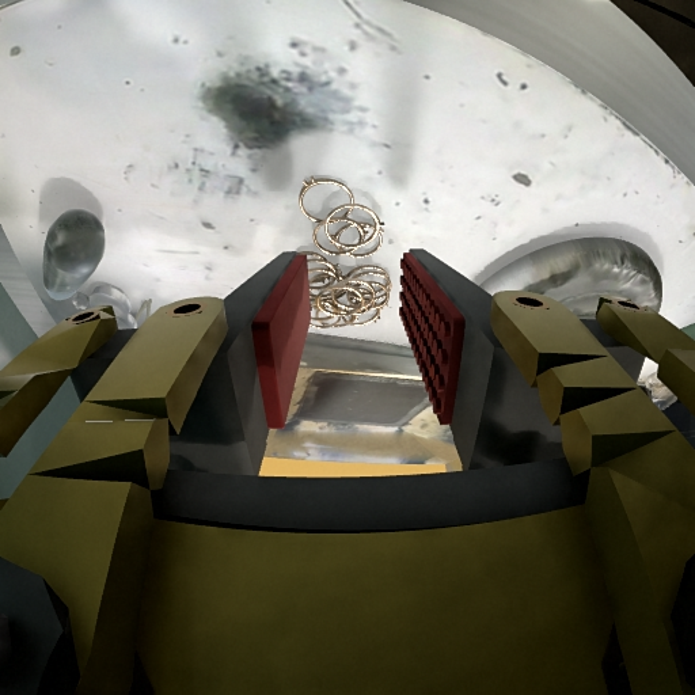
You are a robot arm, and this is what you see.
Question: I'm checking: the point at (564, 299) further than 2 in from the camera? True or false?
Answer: true

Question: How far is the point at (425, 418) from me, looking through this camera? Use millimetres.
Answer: ~425 mm

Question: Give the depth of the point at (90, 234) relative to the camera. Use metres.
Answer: ~0.103 m

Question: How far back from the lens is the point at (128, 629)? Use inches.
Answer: ~0.5 in

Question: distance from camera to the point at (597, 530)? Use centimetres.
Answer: ~1.6 cm

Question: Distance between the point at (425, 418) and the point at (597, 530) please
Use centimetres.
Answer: ~42.3 cm

